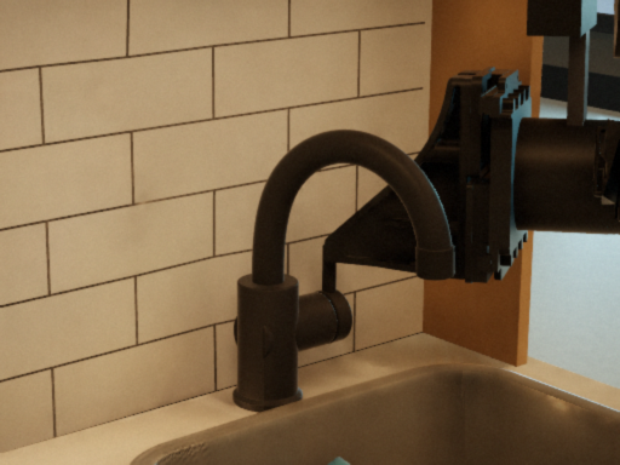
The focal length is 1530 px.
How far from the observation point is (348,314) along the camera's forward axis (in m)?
0.814

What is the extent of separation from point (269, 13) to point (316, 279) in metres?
0.153

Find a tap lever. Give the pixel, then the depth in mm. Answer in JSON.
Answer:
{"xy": [346, 319], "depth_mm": 813}

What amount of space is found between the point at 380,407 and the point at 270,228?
0.119 meters

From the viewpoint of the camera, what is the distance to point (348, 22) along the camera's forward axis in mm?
824

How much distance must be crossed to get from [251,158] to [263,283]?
0.068m

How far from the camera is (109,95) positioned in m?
0.735

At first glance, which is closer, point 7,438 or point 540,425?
point 7,438

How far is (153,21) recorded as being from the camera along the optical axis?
2.437ft

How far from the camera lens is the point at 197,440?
0.741m

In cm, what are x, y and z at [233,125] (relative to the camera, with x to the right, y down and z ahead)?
(-4.0, -5.5, 78.8)

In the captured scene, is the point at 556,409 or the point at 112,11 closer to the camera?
the point at 112,11

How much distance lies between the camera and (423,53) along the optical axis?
866 mm

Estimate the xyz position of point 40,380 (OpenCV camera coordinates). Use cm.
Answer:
(-13.1, 7.2, 74.4)

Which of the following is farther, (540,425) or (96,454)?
(540,425)

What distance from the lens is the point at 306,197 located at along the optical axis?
0.832 metres

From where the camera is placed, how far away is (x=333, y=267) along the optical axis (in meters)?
0.813

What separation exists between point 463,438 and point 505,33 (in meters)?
0.224
